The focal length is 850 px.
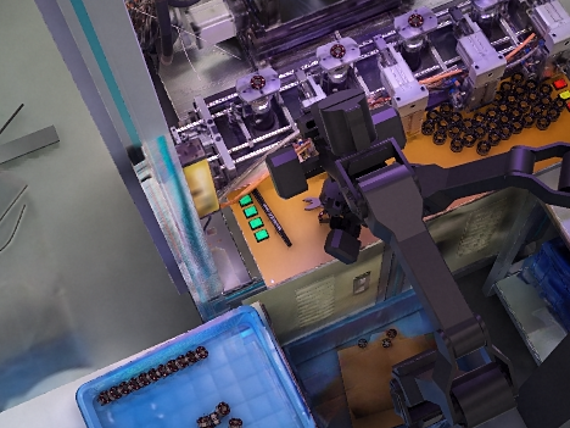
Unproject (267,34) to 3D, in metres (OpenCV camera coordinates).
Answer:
(-0.037, -0.378, 1.808)

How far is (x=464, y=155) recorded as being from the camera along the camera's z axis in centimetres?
160.5

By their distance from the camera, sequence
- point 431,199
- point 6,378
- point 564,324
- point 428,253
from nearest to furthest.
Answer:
point 428,253
point 431,199
point 564,324
point 6,378

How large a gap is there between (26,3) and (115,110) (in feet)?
6.931

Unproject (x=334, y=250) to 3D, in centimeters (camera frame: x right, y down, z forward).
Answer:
(8.3, 6.1, 141.6)

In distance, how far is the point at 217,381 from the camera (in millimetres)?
1661

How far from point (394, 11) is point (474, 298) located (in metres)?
0.916

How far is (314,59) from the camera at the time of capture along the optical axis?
1690mm

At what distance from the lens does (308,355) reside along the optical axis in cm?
235.5

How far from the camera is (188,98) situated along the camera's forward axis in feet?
6.268

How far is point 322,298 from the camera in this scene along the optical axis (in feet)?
6.633

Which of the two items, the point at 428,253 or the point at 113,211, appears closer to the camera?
the point at 428,253

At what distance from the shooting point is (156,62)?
1.954 m

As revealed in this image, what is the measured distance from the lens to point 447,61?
5.391ft

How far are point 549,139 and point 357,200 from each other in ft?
2.599

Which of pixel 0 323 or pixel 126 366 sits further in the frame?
pixel 0 323

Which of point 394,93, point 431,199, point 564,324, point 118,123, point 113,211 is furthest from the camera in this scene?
point 113,211

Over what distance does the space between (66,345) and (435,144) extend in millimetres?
1333

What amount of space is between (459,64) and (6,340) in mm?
1534

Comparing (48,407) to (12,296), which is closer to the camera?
(48,407)

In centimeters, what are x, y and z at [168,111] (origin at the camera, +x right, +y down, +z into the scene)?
(-26.2, -23.1, 193.5)

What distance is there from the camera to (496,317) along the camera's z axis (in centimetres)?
241.3

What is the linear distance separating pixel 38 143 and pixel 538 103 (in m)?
1.657
